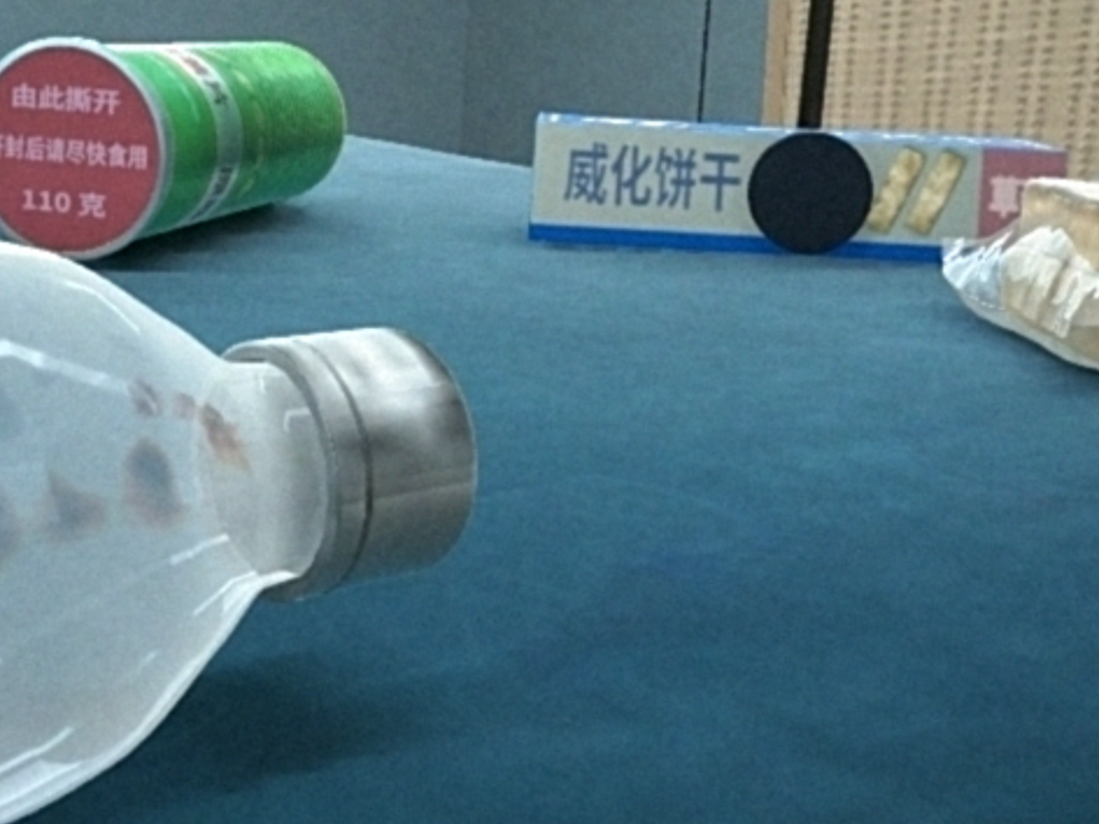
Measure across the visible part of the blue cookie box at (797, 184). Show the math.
Physical size ≈ 4.9 cm
Edge pixels: (794, 255), (801, 130)
Size in the image = √((801 - 794)² + (255 - 130)²) = 125 px
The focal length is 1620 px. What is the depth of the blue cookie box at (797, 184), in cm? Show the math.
Depth = focal length × physical size / size in the image = 1620 × 4.9 / 125 = 63.5 cm
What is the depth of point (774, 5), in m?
1.71
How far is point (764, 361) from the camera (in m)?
0.44
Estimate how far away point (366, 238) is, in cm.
63.0
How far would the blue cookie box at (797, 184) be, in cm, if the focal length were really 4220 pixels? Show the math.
Depth = focal length × physical size / size in the image = 4220 × 4.9 / 125 = 165.4 cm
